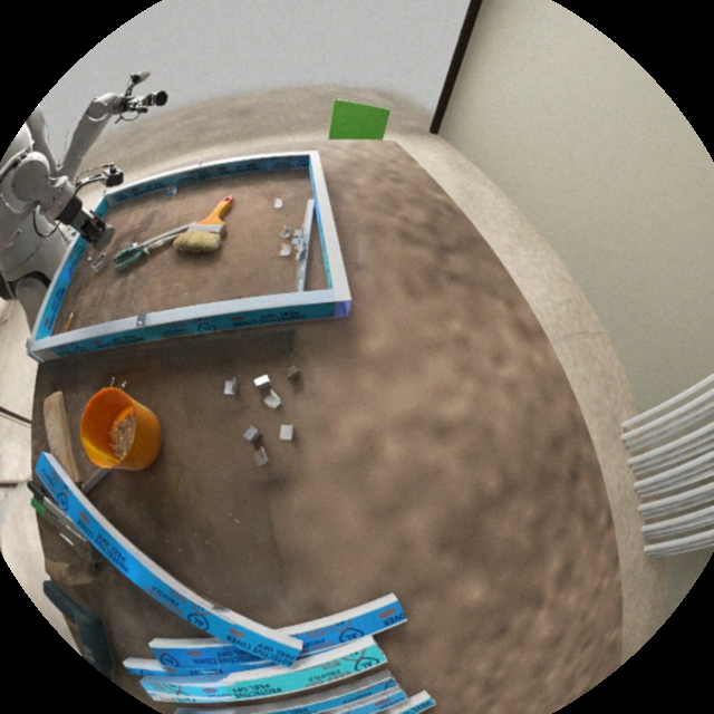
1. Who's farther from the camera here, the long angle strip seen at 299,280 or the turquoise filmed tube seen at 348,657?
long angle strip
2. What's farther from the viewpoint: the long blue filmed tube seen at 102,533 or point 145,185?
point 145,185
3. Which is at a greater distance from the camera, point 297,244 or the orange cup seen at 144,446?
point 297,244
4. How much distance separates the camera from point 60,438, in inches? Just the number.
11.5
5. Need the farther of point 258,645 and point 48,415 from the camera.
point 48,415
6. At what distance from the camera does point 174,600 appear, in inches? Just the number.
8.7
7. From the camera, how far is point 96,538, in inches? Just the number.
8.9
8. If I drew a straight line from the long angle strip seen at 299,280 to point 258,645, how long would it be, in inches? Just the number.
24.4
